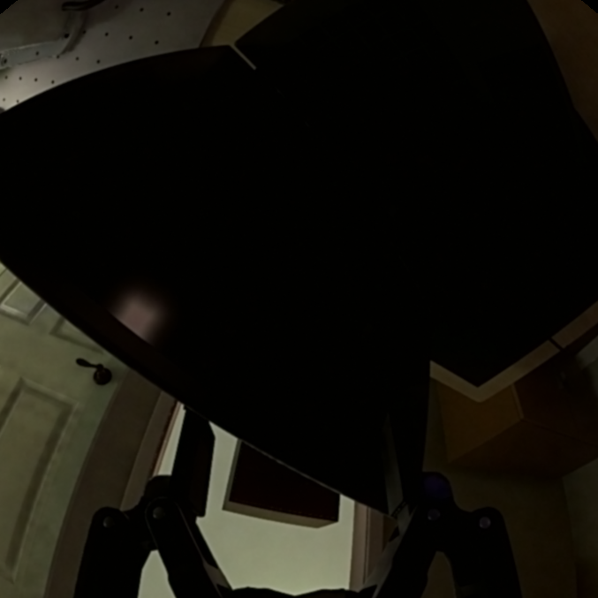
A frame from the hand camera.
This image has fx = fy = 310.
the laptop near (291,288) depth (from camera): 15.3cm.
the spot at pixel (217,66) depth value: 16.8cm.
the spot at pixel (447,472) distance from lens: 115.8cm.
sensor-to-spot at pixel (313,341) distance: 15.4cm.
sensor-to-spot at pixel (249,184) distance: 15.4cm.
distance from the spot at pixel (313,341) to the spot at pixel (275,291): 3.2cm.
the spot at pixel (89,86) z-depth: 9.4cm.
